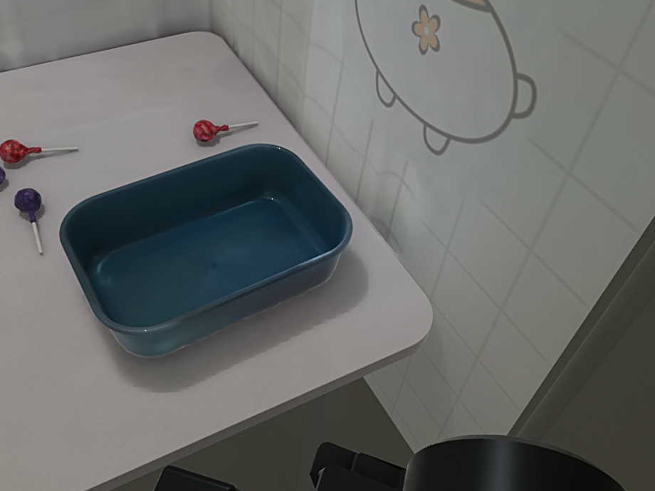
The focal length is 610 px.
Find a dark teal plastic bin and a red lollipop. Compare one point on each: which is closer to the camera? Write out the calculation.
Dark teal plastic bin: at (191, 287), depth ≈ 58.0 cm
Red lollipop: at (209, 133), depth ≈ 71.2 cm
Depths: 58.0 < 71.2
Closer to the camera: dark teal plastic bin
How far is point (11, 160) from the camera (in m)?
0.677
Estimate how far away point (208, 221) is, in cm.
63.8
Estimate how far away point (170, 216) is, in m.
0.627
